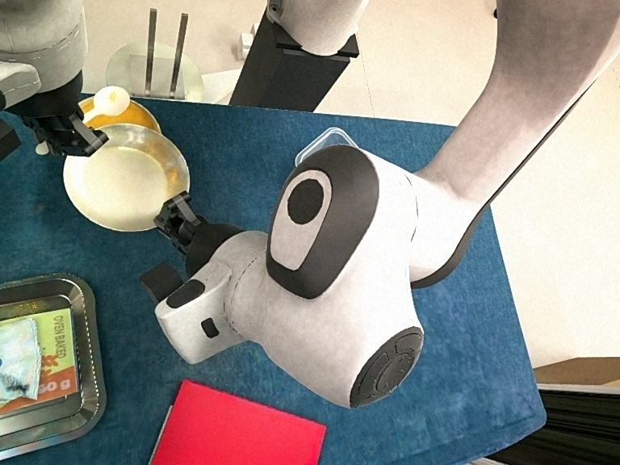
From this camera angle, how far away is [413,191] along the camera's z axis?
303 mm

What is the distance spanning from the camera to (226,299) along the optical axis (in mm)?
340

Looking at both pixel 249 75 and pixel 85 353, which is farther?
pixel 249 75

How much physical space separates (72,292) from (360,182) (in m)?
0.425

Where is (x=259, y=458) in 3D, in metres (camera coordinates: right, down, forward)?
(-0.066, 0.296, 0.549)

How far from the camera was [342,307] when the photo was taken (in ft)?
0.885

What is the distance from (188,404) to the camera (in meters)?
0.534

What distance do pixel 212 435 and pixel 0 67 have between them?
46.1cm

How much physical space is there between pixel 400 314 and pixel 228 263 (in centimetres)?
15.1

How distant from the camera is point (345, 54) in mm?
812

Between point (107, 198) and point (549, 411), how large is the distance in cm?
109.3

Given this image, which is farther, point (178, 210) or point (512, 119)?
point (178, 210)

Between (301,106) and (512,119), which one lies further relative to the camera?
(301,106)

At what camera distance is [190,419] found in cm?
53.1

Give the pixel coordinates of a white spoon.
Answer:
[119, 98]

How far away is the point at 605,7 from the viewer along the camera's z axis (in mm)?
223

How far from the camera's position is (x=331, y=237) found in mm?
267

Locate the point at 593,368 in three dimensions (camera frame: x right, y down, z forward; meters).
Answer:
(1.033, 0.495, 1.523)
